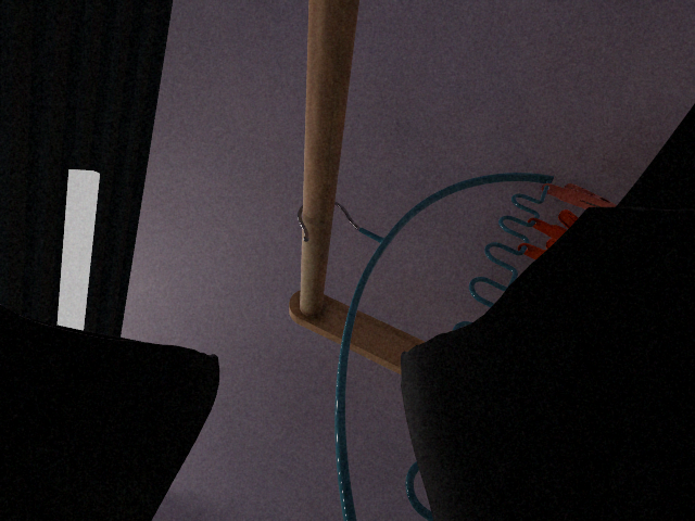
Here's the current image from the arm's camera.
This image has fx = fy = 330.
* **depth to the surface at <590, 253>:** 1.0 inches.
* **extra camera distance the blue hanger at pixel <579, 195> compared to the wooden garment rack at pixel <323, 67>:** 6.6 inches.
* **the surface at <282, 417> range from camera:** 24.7 inches.
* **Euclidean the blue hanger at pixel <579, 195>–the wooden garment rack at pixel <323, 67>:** 12.5 inches.
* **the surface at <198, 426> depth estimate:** 3.5 inches.
